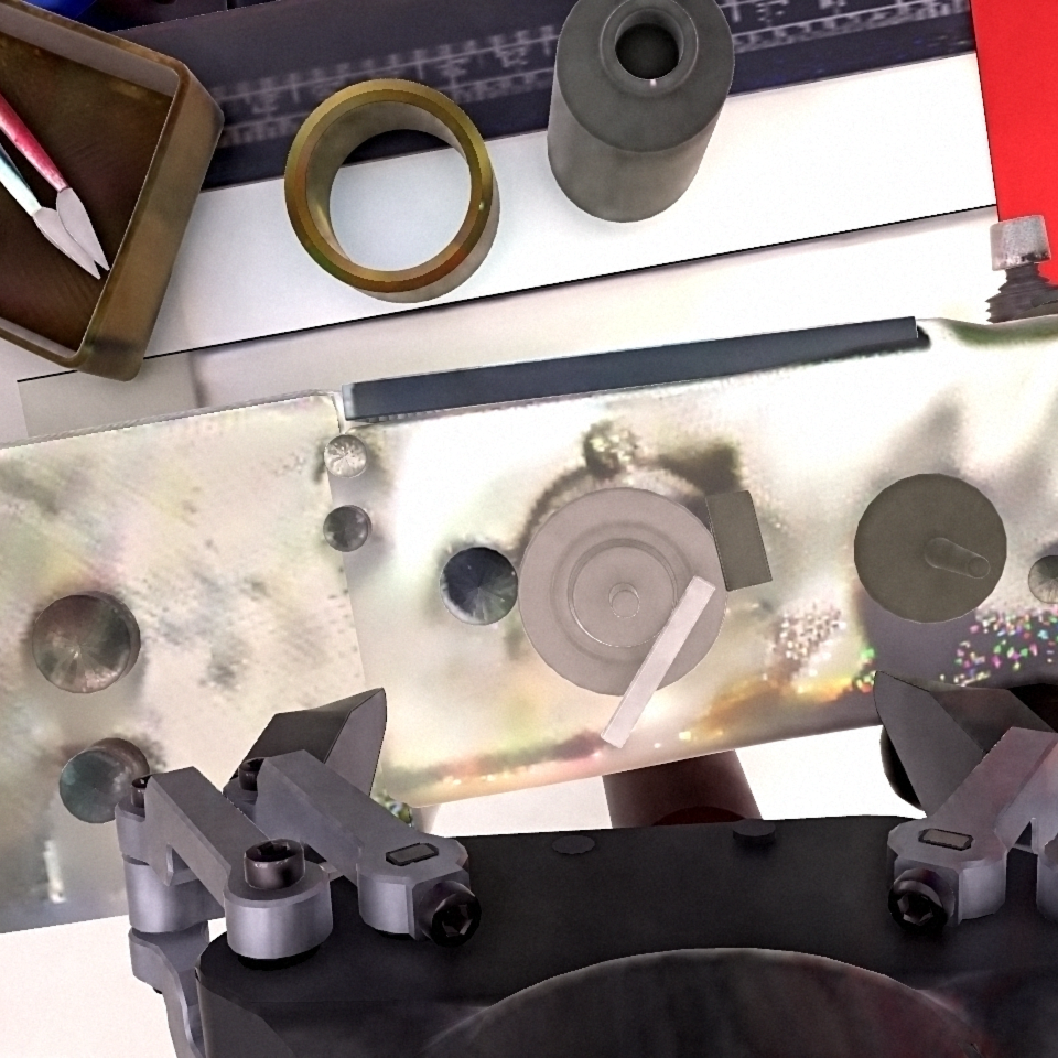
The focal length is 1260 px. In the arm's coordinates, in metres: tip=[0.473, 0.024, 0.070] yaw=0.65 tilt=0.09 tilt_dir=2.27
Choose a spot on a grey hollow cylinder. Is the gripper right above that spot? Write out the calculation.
Grey hollow cylinder: at (616, 123)
Spot straight below the gripper: (617, 635)
Offset right in the picture ≈ 0.009 m
Offset up in the picture ≈ 0.135 m
Picture right, in the arm's axes = (cos(yaw), sin(yaw)) = (cos(0.65), sin(0.65)) = (0.796, 0.605)
Picture up, in the arm's axes = (-sin(yaw), cos(yaw)) = (-0.605, 0.796)
Move = offset right * picture right + offset up * picture up = 0.009 * (0.796, 0.605) + 0.135 * (-0.605, 0.796) = (-0.075, 0.113) m
New position = tip + move = (0.473, 0.024) + (-0.075, 0.113) = (0.398, 0.137) m
Length of the move = sqrt((-0.075)^2 + 0.113^2) = 0.136 m
Lined up (within 0.02 m)? 0.136 >= 0.02, so no
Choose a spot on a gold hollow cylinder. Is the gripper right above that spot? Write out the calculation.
Gold hollow cylinder: at (471, 248)
Spot straight below the gripper: (617, 635)
Offset right in the picture ≈ -0.043 m
Offset up in the picture ≈ 0.112 m
Picture right, in the arm's axes = (cos(yaw), sin(yaw)) = (cos(0.65), sin(0.65)) = (0.796, 0.605)
Picture up, in the arm's axes = (-sin(yaw), cos(yaw)) = (-0.605, 0.796)
Move = offset right * picture right + offset up * picture up = -0.043 * (0.796, 0.605) + 0.112 * (-0.605, 0.796) = (-0.102, 0.063) m
New position = tip + move = (0.473, 0.024) + (-0.102, 0.063) = (0.371, 0.087) m
Length of the move = sqrt((-0.102)^2 + 0.063^2) = 0.120 m
Lined up (within 0.02 m)? 0.120 >= 0.02, so no
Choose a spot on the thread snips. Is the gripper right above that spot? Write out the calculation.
Thread snips: at (69, 223)
Spot straight below the gripper: (617, 635)
Offset right in the picture ≈ -0.207 m
Offset up in the picture ≈ 0.136 m
Picture right, in the arm's axes = (cos(yaw), sin(yaw)) = (cos(0.65), sin(0.65)) = (0.796, 0.605)
Picture up, in the arm's axes = (-sin(yaw), cos(yaw)) = (-0.605, 0.796)
Move = offset right * picture right + offset up * picture up = -0.207 * (0.796, 0.605) + 0.136 * (-0.605, 0.796) = (-0.247, -0.017) m
New position = tip + move = (0.473, 0.024) + (-0.247, -0.017) = (0.226, 0.007) m
Length of the move = sqrt((-0.247)^2 + (-0.017)^2) = 0.248 m
Lined up (within 0.02 m)? 0.248 >= 0.02, so no
